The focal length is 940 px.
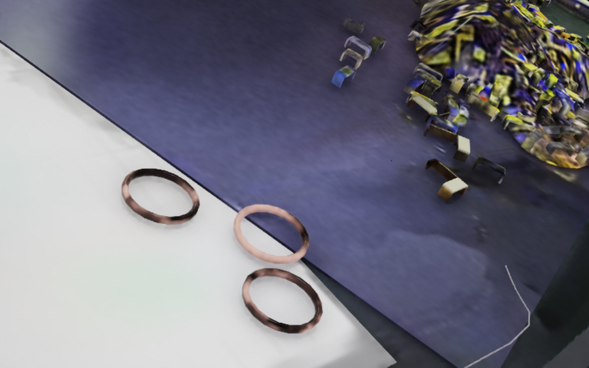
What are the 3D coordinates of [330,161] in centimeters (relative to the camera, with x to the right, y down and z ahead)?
(1.3, -0.8, 33.4)

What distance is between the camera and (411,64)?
0.422m

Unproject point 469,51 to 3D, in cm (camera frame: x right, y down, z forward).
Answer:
(7.9, -6.0, 42.5)

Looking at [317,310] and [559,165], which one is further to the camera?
[559,165]

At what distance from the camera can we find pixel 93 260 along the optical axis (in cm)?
25.3

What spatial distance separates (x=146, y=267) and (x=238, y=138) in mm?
78

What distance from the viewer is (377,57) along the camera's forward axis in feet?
1.363

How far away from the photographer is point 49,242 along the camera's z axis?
252mm

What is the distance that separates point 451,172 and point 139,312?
0.149 m

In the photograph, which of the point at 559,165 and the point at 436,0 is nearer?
the point at 559,165

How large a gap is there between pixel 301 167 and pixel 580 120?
6.64 inches

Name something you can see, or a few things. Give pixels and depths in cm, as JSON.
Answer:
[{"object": "small bent clip", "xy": [422, 102], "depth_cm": 38.3}, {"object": "small metal ring", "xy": [138, 172], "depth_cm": 28.4}, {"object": "dark clip", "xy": [480, 159], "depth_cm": 36.3}]

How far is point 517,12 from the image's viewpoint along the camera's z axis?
1.488 ft

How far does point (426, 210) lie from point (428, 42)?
0.126m

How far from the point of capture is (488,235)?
33.4cm

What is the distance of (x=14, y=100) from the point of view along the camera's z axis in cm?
29.6

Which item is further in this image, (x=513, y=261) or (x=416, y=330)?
(x=513, y=261)

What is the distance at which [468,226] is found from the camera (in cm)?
33.4
